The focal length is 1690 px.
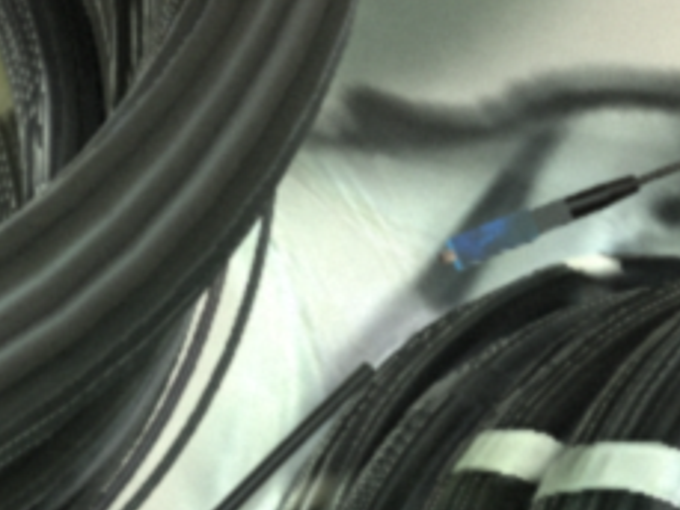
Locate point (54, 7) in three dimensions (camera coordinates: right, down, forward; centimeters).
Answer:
(-6.9, -6.0, 40.4)

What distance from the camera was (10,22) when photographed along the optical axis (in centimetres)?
42.1

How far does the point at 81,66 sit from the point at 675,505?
0.559ft

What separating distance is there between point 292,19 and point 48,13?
0.213m

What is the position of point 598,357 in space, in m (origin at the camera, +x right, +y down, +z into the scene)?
(0.060, 0.024, 0.403)

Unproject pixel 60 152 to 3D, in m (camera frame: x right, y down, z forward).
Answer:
(-0.066, -0.025, 0.399)

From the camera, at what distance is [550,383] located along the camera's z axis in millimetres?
402

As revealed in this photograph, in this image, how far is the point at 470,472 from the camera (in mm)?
392

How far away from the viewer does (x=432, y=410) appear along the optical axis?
0.424 meters

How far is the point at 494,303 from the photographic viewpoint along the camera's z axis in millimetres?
481

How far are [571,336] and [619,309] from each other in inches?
0.60

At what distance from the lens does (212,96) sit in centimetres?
19.4

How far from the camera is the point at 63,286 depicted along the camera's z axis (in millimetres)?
178

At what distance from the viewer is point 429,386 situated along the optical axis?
45.5 cm

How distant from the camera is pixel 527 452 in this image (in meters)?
0.383

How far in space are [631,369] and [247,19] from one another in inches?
7.62
